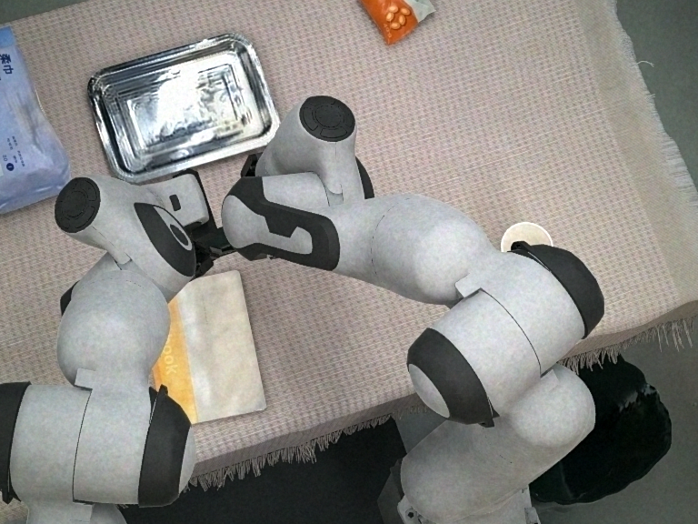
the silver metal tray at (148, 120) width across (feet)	0.8
